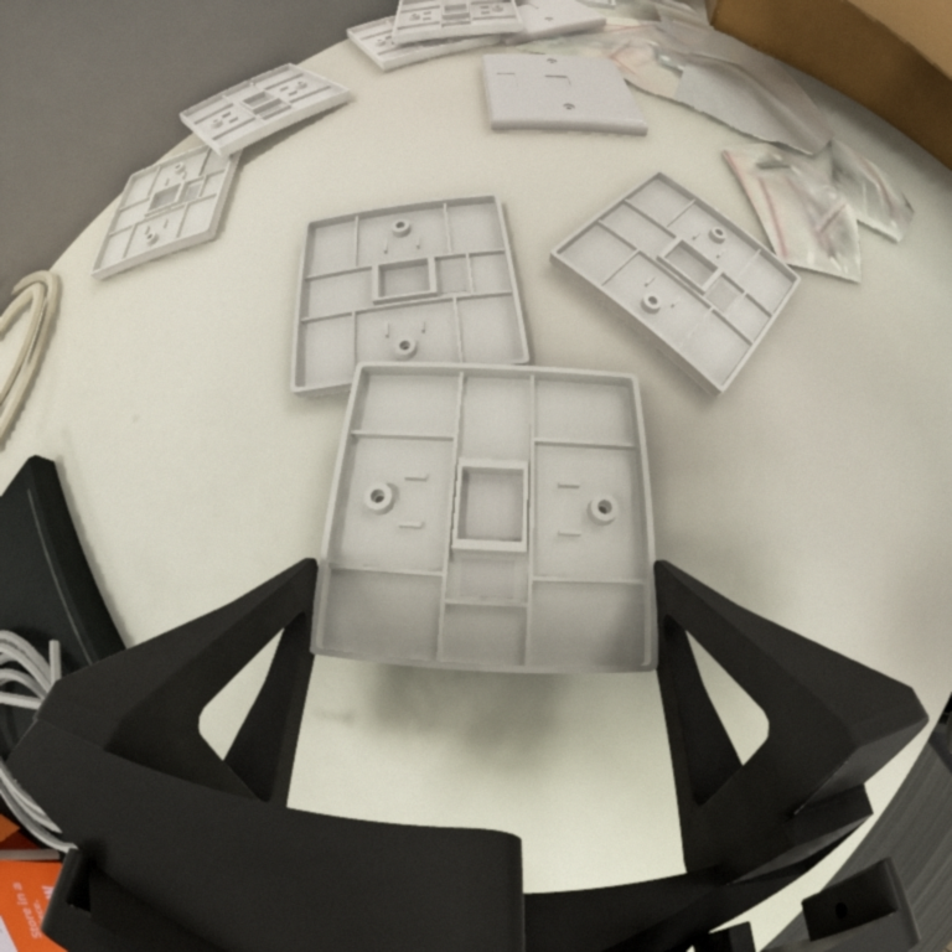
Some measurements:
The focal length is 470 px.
Query: open gripper how much for the white faceplate seen at column 462, row 475 in mm?
Result: roughly 91 millimetres
Query: Estimate how far from the lens the white faceplate seen at column 462, row 475 is. Use mm.
Result: roughly 131 millimetres
